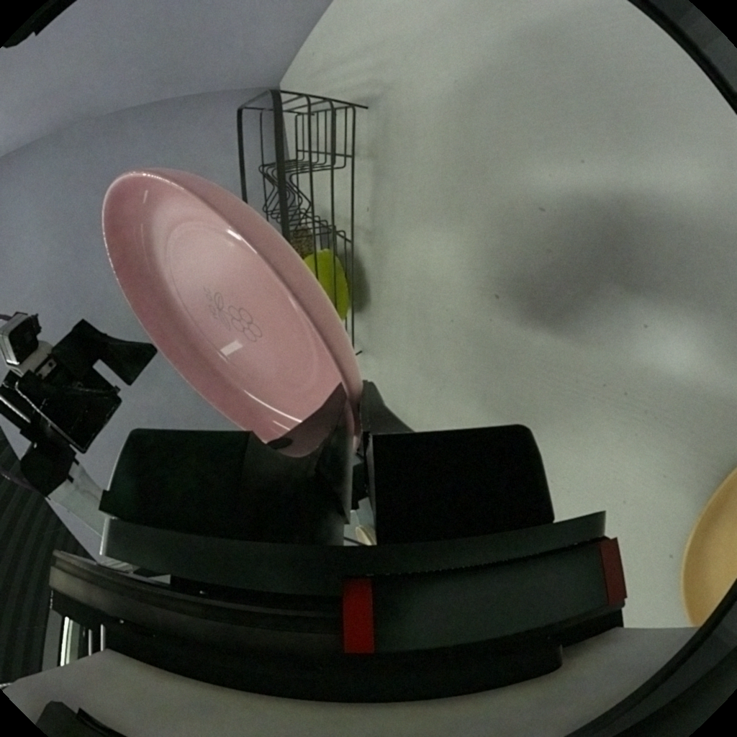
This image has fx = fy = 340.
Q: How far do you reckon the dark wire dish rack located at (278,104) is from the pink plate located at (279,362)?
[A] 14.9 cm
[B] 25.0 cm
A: [B] 25.0 cm
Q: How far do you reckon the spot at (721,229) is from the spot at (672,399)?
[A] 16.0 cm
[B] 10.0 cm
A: [B] 10.0 cm
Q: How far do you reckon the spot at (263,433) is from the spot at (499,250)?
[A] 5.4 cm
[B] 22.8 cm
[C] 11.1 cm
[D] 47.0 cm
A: [B] 22.8 cm
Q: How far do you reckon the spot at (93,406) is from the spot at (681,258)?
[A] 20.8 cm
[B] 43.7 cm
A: [B] 43.7 cm
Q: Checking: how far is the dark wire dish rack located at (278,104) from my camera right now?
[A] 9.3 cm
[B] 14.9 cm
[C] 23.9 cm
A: [C] 23.9 cm
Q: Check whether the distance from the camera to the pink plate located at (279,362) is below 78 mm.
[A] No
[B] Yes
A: [A] No
